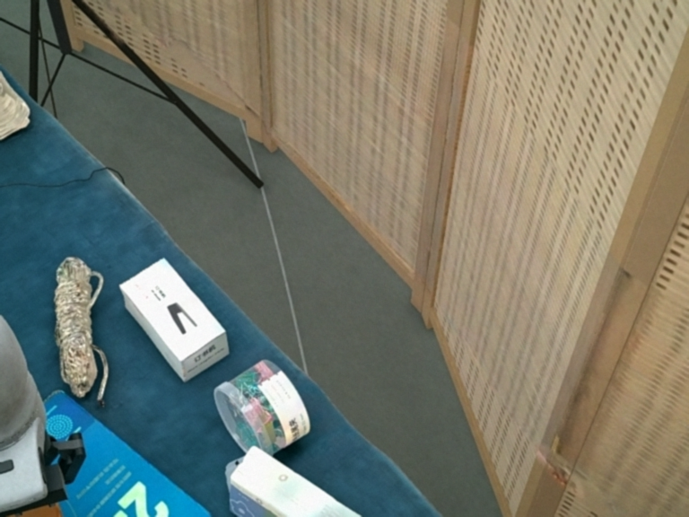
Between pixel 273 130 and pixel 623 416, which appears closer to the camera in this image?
pixel 623 416

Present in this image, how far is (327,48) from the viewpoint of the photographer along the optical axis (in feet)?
7.28

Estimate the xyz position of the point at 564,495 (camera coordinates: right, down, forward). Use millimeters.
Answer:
(321, 346, 1969)

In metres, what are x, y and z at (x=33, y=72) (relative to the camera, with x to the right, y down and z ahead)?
(-0.550, -0.330, 2.390)

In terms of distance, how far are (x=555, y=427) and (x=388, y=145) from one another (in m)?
0.62

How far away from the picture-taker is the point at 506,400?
207.7 cm

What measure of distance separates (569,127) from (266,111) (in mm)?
1119

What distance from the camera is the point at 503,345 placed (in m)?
2.02

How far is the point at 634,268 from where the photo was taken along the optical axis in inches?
57.44

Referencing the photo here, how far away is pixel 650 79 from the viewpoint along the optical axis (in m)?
1.31

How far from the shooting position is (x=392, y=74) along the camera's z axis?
2.08 m

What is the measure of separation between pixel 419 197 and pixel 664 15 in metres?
1.02

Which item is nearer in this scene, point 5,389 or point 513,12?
point 5,389

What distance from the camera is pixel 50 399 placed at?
5.061 ft

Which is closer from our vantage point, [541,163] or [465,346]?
[541,163]

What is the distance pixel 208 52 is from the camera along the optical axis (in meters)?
2.56

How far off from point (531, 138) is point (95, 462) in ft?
2.17
